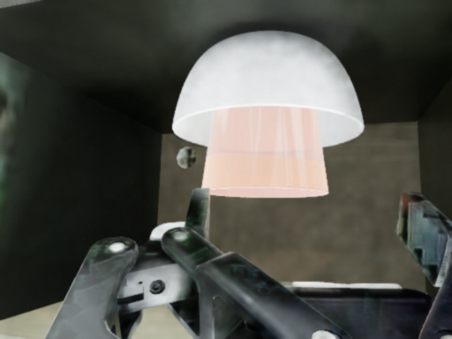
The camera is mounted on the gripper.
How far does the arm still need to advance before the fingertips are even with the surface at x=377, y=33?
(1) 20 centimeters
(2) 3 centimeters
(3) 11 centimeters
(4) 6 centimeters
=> (4) 6 centimeters
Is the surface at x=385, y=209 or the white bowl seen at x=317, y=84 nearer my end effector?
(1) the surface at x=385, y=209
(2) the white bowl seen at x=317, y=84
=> (2) the white bowl seen at x=317, y=84
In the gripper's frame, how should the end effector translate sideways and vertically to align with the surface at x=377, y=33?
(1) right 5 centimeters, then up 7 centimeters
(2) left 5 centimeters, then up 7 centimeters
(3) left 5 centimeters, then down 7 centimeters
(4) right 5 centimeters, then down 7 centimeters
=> (1) right 5 centimeters, then up 7 centimeters
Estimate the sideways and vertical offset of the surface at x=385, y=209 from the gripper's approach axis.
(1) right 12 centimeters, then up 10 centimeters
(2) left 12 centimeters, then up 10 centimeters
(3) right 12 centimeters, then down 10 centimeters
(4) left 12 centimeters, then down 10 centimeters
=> (3) right 12 centimeters, then down 10 centimeters
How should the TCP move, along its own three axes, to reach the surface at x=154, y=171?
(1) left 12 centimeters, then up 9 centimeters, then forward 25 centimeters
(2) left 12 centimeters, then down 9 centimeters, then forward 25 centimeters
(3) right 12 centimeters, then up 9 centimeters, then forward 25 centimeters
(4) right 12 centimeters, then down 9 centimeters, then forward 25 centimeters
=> (2) left 12 centimeters, then down 9 centimeters, then forward 25 centimeters
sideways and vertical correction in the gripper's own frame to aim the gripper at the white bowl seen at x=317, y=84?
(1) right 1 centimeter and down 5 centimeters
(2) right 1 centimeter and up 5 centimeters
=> (2) right 1 centimeter and up 5 centimeters
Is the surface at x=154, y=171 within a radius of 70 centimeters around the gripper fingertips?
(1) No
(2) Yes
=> (2) Yes
